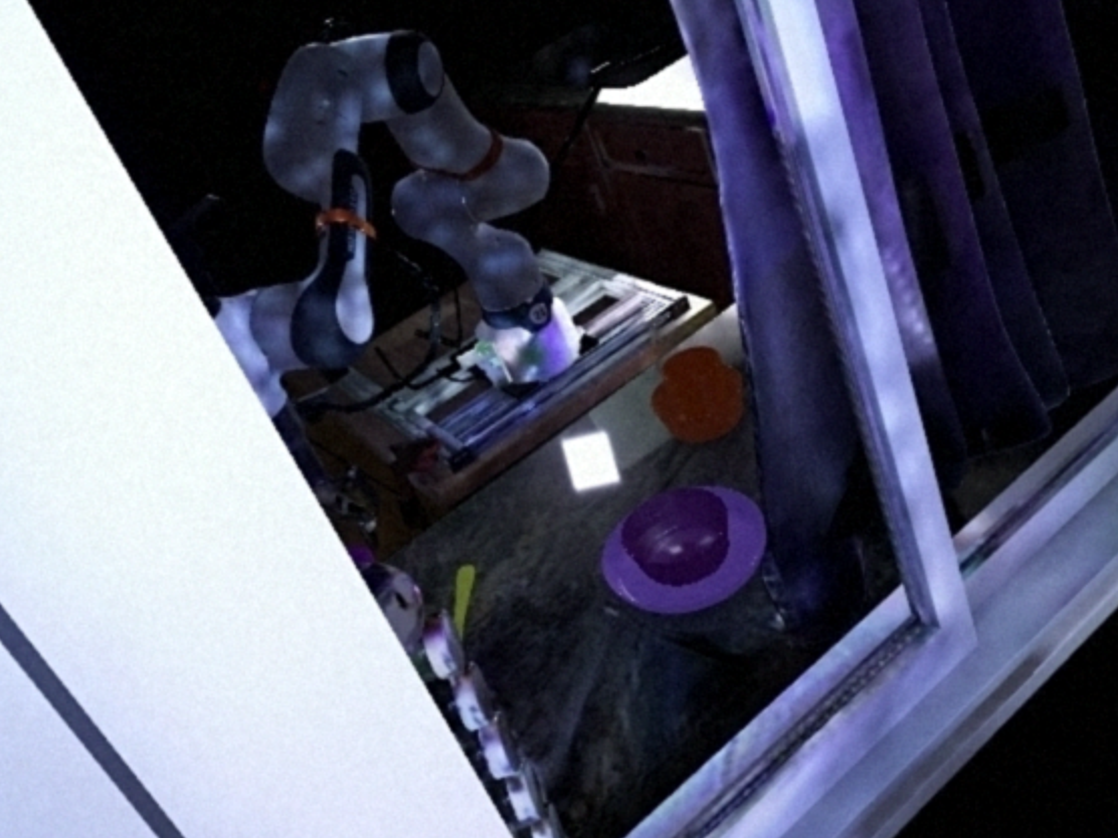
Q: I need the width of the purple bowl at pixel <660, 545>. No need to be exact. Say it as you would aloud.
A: twelve centimetres
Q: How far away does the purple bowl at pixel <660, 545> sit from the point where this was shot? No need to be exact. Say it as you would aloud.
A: one hundred twenty-two centimetres
